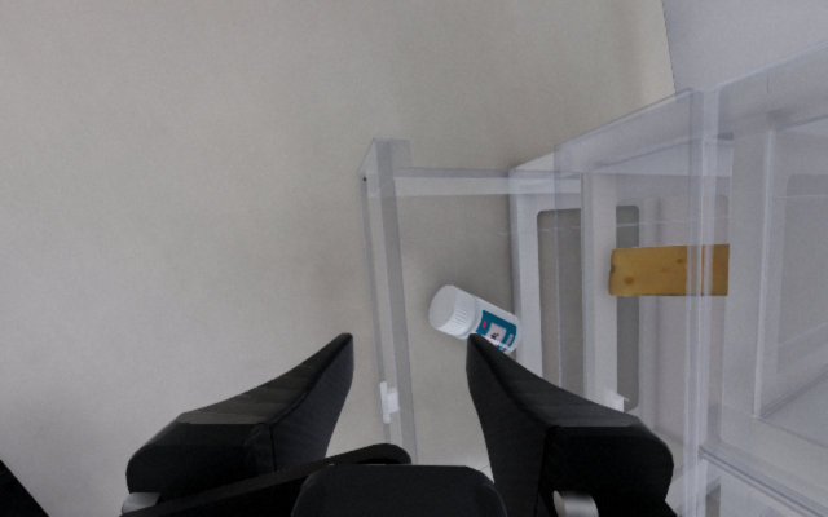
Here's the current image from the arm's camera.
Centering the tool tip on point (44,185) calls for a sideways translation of 0.205 meters to the left.
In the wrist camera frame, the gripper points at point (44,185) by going up.
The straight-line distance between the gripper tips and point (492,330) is 0.097 meters.
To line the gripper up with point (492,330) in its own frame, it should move 0.062 meters to the right and 0.027 meters down.
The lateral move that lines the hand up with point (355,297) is 0.046 meters to the left.
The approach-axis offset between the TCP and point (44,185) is 0.042 meters.
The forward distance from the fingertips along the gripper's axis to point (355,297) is 0.087 meters.
